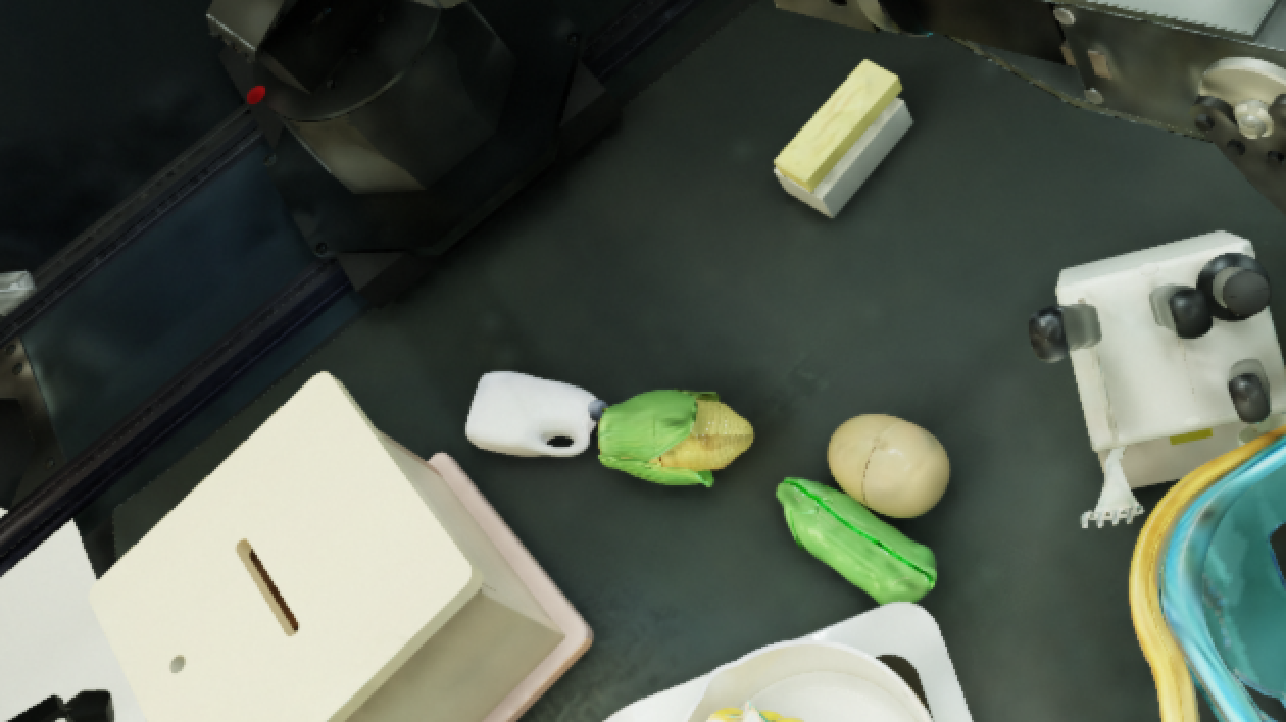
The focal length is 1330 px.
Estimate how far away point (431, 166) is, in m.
0.762
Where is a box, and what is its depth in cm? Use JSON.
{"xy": [390, 604], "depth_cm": 56.0}
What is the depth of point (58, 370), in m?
0.868
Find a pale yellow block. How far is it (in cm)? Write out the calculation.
Location: (868, 90)
Edge pixels: (790, 179), (885, 71)
Apparent size = √((885 − 790)² + (179 − 71)²) = 144 px
Actual size ≈ 7.7 cm
Distance = focal length × actual size / apparent size = 1330 × 7.7 / 144 = 71.1 cm
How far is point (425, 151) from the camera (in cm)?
75.3
